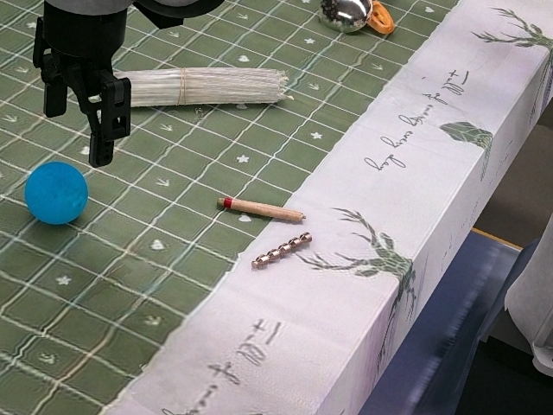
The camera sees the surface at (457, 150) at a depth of 1.50m.
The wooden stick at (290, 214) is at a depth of 1.34m.
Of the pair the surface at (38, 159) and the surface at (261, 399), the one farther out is the surface at (38, 159).
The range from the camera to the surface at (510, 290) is 1.27m.
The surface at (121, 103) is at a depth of 1.15m.
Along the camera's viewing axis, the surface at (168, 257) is 1.27m out.
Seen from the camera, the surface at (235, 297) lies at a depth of 1.24m.
